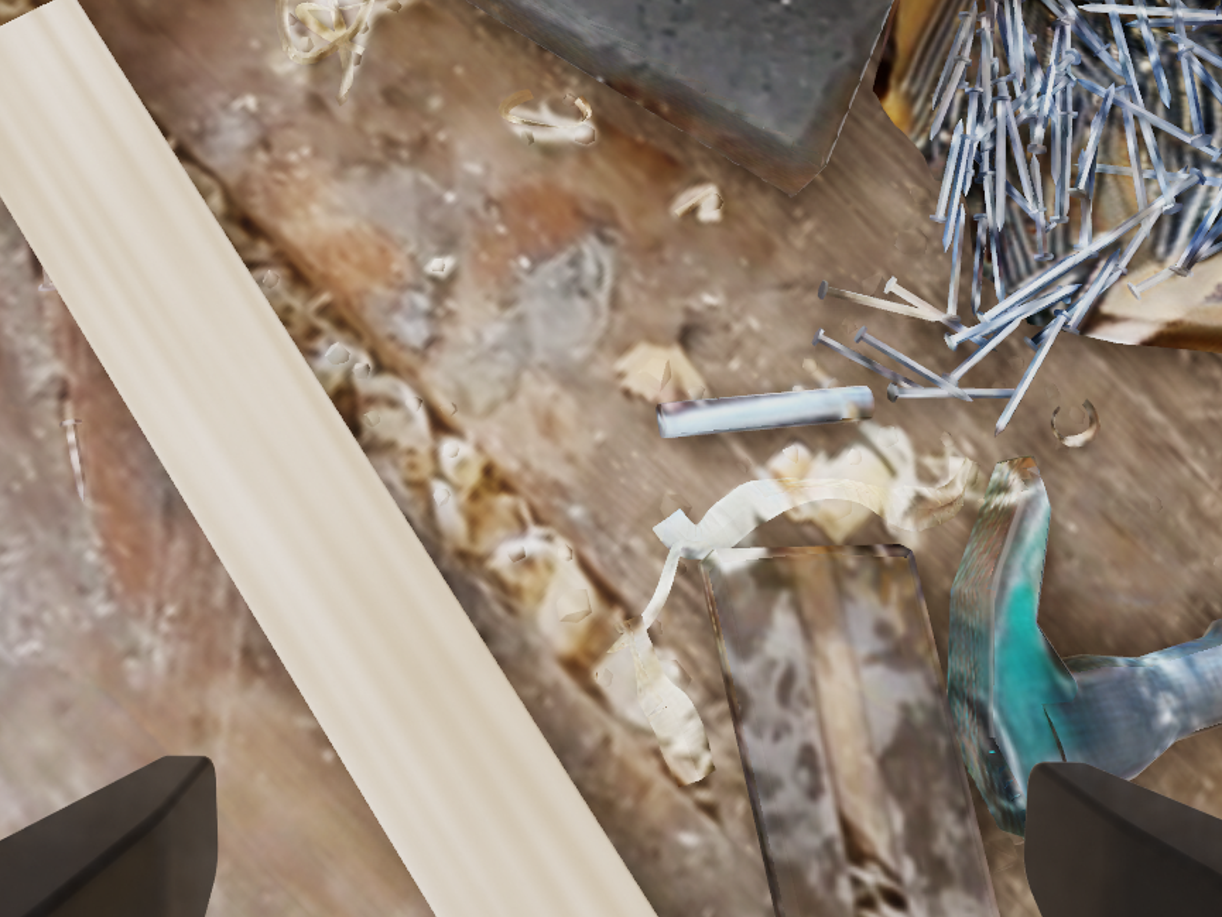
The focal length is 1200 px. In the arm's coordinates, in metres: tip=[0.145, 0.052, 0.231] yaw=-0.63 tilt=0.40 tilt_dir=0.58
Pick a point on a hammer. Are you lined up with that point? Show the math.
Hammer: pixel (996, 642)
Spot straight below the gripper: (460, 711)
Error right in the picture ≈ 0.110 m
Error up in the picture ≈ 0.014 m
Picture right, in the arm's axes = (cos(yaw), sin(yaw)) = (cos(-0.63), sin(-0.63)) = (0.808, -0.589)
Picture up, in the arm's axes = (-sin(yaw), cos(yaw)) = (0.589, 0.808)
Move = error right * picture right + error up * picture up = 0.110 * (0.808, -0.589) + 0.014 * (0.589, 0.808) = (0.097, -0.053) m
Goal = tip + move = (0.145, 0.052) + (0.097, -0.053) = (0.242, -0.001) m
Length of the move = sqrt(0.097^2 + (-0.053)^2) = 0.111 m
Lined up (within 0.02 m)? 0.111 >= 0.02, so no
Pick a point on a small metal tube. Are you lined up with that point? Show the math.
Small metal tube: pixel (772, 407)
Spot straight below the gripper: (460, 711)
Error right in the picture ≈ 0.069 m
Error up in the picture ≈ 0.063 m
Picture right, in the arm's axes = (cos(yaw), sin(yaw)) = (cos(-0.63), sin(-0.63)) = (0.808, -0.589)
Picture up, in the arm's axes = (-sin(yaw), cos(yaw)) = (0.589, 0.808)
Move = error right * picture right + error up * picture up = 0.069 * (0.808, -0.589) + 0.063 * (0.589, 0.808) = (0.093, 0.010) m
Goal = tip + move = (0.145, 0.052) + (0.093, 0.010) = (0.238, 0.062) m
Length of the move = sqrt(0.093^2 + 0.010^2) = 0.094 m
Lined up (within 0.02 m)? 0.094 >= 0.02, so no
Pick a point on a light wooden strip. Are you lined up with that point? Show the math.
Light wooden strip: pixel (413, 649)
Spot straight below the gripper: (460, 711)
Error right in the picture ≈ -0.010 m
Error up in the picture ≈ 0.012 m
Picture right, in the arm's axes = (cos(yaw), sin(yaw)) = (cos(-0.63), sin(-0.63)) = (0.808, -0.589)
Picture up, in the arm's axes = (-sin(yaw), cos(yaw)) = (0.589, 0.808)
Move = error right * picture right + error up * picture up = -0.010 * (0.808, -0.589) + 0.012 * (0.589, 0.808) = (-0.001, 0.016) m
Goal = tip + move = (0.145, 0.052) + (-0.001, 0.016) = (0.144, 0.068) m
Length of the move = sqrt((-0.001)^2 + 0.016^2) = 0.016 m
Lined up (within 0.02 m)? 0.016 < 0.02, so yes
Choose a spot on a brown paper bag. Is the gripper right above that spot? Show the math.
Brown paper bag: pixel (1091, 31)
Spot straight below the gripper: (460, 711)
Error right in the picture ≈ 0.150 m
Error up in the picture ≈ 0.155 m
Picture right, in the arm's axes = (cos(yaw), sin(yaw)) = (cos(-0.63), sin(-0.63)) = (0.808, -0.589)
Picture up, in the arm's axes = (-sin(yaw), cos(yaw)) = (0.589, 0.808)
Move = error right * picture right + error up * picture up = 0.150 * (0.808, -0.589) + 0.155 * (0.589, 0.808) = (0.212, 0.037) m
Goal = tip + move = (0.145, 0.052) + (0.212, 0.037) = (0.357, 0.089) m
Length of the move = sqrt(0.212^2 + 0.037^2) = 0.215 m
Lined up (within 0.02 m)? 0.215 >= 0.02, so no
